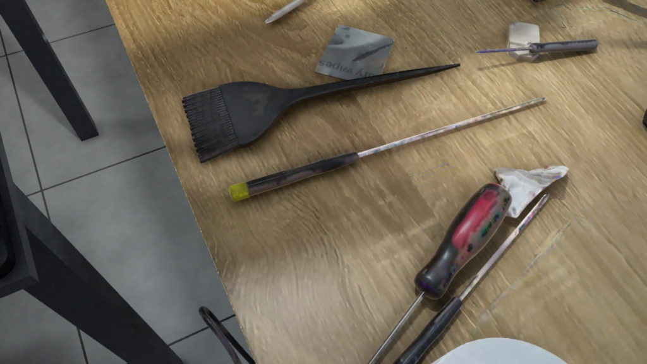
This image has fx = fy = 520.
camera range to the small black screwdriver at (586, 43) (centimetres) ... 39.5
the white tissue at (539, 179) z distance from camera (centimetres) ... 32.8
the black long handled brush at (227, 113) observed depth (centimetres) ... 35.2
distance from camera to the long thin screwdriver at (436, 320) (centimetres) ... 28.3
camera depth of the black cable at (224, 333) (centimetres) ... 32.4
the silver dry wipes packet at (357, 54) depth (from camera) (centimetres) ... 38.8
